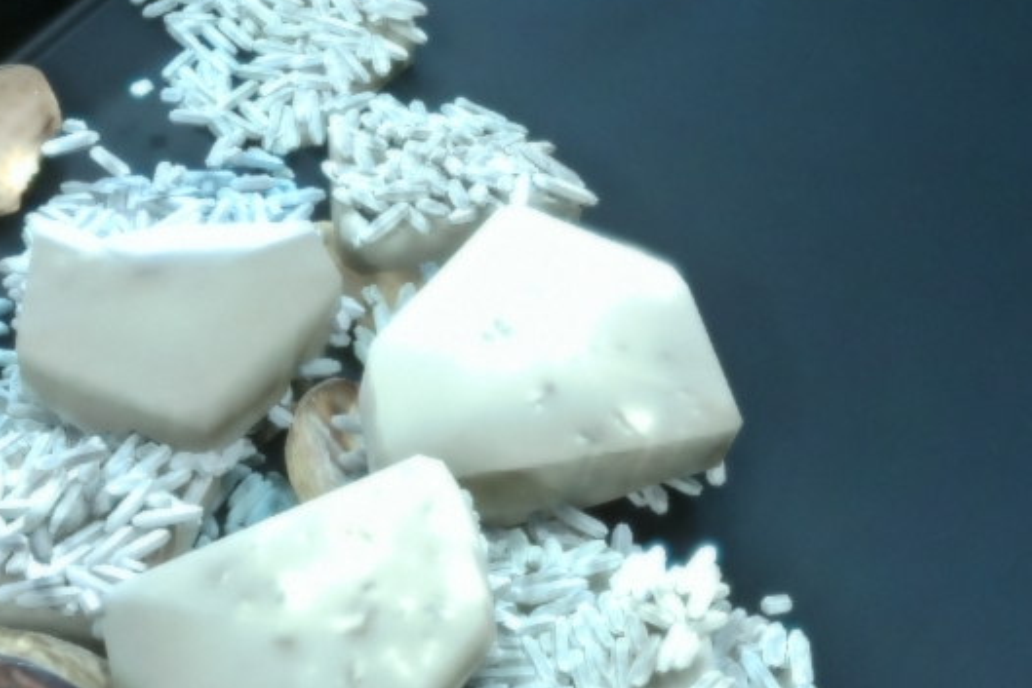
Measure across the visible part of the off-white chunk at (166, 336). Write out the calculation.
Real span ≈ 4.0 cm
Endpoints: (17, 364), (355, 302)
Span in the image = √((355 - 17)² + (364 - 302)²) = 344 px
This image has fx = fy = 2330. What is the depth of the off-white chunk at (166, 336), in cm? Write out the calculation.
Depth = focal length · real span / span in the image = 2330 · 4.0 / 344 = 27.1 cm
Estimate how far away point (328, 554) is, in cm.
22.8
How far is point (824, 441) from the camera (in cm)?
26.8
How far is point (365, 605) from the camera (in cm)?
22.4
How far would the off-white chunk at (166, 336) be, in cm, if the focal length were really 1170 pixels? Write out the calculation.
Depth = focal length · real span / span in the image = 1170 · 4.0 / 344 = 13.6 cm
